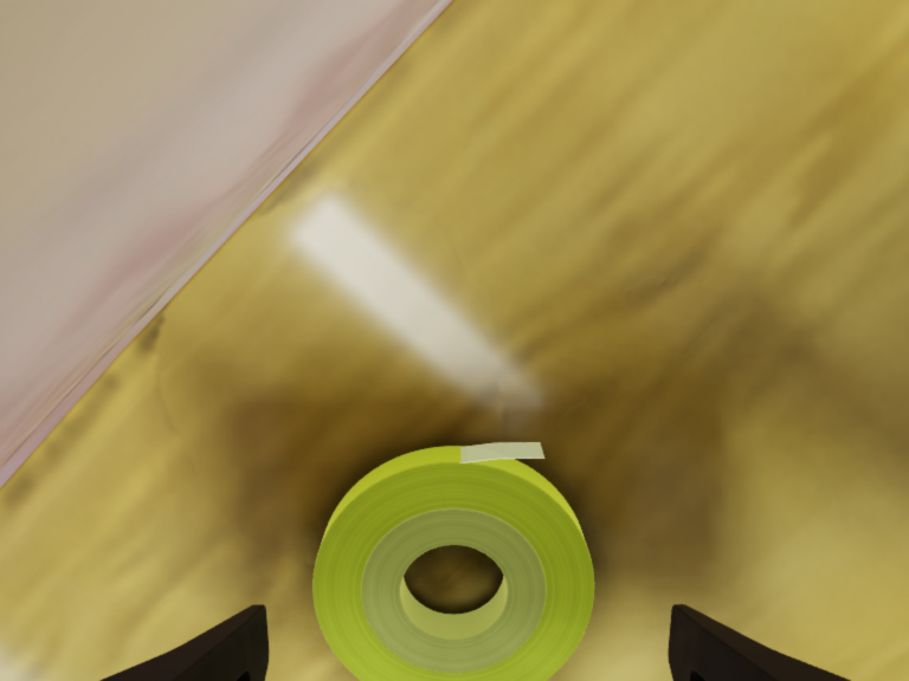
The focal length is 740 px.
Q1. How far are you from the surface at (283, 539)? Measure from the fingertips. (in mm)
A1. 54 mm.

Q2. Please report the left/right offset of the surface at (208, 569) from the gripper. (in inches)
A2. Left by 2.6 in.

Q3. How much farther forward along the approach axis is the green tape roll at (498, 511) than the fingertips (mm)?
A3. 17 mm.

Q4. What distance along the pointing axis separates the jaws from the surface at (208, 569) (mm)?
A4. 27 mm.

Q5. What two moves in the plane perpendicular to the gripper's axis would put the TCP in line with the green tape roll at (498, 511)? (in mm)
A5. Right by 7 mm / up by 20 mm.

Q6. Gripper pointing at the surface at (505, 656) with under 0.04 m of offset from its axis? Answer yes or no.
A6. Yes.

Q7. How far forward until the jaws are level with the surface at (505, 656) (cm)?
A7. 1.6 cm.

